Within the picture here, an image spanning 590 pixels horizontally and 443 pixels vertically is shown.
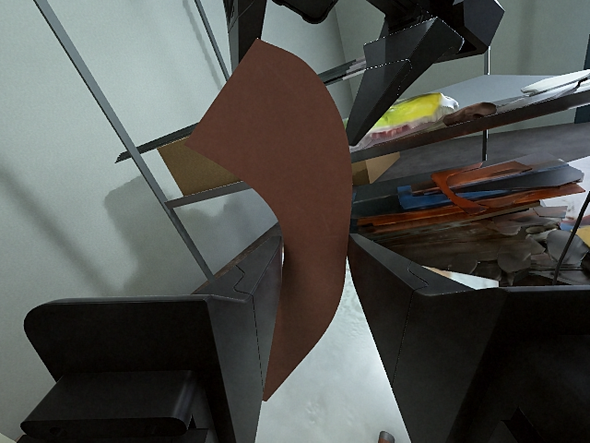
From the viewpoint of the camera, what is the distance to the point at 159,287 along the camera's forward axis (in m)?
1.190

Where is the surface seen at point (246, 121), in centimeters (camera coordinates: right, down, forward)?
(-1.7, -3.6, 8.8)

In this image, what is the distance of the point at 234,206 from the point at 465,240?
116.4 centimetres

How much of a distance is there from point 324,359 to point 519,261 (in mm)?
627

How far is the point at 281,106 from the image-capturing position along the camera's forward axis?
0.284 feet

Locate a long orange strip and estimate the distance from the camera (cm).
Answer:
(420, 215), 68.1 cm

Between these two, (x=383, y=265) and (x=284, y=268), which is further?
(x=284, y=268)

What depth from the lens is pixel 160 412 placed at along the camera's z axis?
0.036 m

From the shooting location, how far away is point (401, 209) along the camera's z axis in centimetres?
72.5

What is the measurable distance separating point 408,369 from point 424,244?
0.773m

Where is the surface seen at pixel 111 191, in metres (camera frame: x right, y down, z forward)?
(-0.771, -0.126, 1.025)

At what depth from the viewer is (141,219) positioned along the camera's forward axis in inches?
43.91

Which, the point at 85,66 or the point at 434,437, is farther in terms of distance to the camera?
the point at 85,66

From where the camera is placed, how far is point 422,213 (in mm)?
686

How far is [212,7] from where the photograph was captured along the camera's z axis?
129.8 centimetres

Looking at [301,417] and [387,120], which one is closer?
[301,417]

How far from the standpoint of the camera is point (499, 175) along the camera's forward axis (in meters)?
0.678

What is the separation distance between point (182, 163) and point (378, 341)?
26.57 inches
